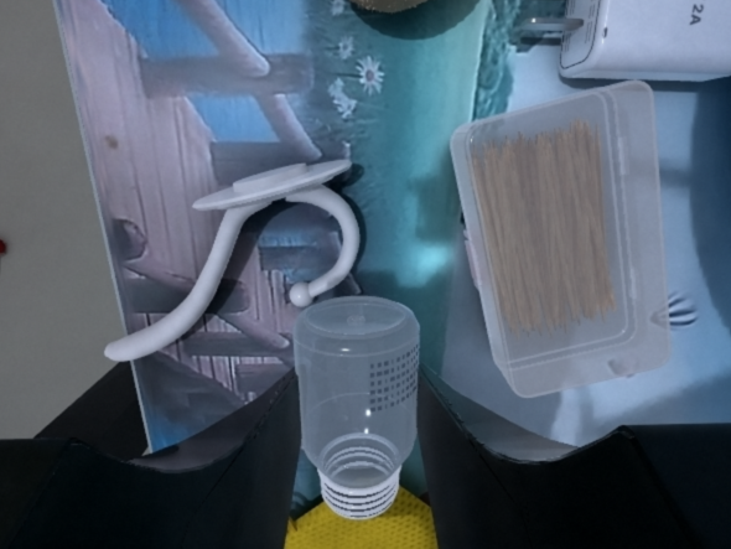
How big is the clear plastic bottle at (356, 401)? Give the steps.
True size ≈ 7.6 cm
Edges: (356, 296), (356, 518)
Size in the image = 518 - 296 = 222 px
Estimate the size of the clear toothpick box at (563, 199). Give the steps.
True size ≈ 9.3 cm
Edges: (548, 100), (593, 382)
Size in the image = sqrt((593 - 548)^2 + (382 - 100)^2) = 286 px
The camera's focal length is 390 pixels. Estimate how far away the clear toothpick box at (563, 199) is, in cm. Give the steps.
Distance = focal length * true size / size in the image = 390 * 9.3 / 286 = 12.7 cm
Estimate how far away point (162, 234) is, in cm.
14.1
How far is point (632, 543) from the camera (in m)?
0.033
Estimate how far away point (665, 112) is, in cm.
13.3
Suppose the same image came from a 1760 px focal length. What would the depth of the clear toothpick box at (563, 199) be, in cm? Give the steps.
Distance = focal length * true size / size in the image = 1760 * 9.3 / 286 = 57.2 cm
